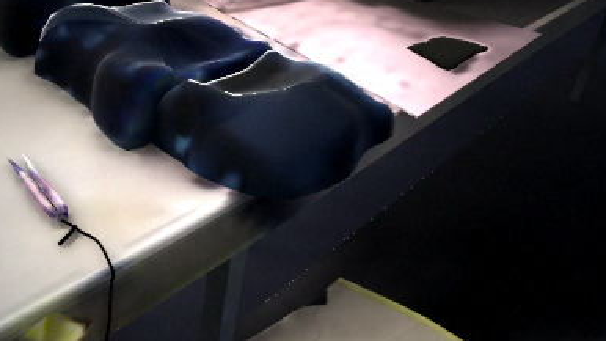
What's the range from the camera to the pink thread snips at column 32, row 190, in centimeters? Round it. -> about 56cm
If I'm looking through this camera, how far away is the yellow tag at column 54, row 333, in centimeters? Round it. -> about 45cm
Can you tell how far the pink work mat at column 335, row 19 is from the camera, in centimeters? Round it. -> about 111cm
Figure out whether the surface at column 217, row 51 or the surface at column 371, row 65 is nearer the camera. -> the surface at column 217, row 51
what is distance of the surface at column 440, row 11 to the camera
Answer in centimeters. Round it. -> about 125cm
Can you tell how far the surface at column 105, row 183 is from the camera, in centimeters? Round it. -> about 60cm
